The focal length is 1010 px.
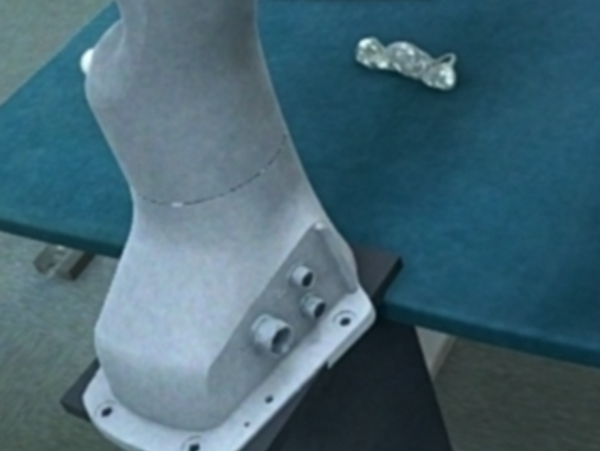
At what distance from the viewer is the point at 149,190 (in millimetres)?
640

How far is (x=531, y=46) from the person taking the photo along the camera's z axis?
914 millimetres

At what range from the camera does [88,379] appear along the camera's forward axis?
0.743m

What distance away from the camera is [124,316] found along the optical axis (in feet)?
2.207

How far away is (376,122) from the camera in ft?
2.932

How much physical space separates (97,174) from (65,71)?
0.700ft

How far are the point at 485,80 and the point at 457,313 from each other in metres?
0.275

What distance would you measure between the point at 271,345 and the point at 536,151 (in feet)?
0.965

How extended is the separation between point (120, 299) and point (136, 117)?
0.465ft

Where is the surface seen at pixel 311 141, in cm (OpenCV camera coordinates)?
(1.1, -7.5, 89.9)

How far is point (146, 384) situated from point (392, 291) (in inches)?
7.48

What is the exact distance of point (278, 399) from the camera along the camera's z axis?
2.214 feet

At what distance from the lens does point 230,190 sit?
0.634 metres

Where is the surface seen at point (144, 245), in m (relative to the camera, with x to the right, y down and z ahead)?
(-0.102, 0.013, 0.673)

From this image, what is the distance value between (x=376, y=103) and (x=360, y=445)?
1.014ft

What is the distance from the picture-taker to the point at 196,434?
67.1cm

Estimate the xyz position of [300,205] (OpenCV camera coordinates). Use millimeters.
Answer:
(0, -14, 675)

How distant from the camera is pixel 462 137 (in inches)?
33.26
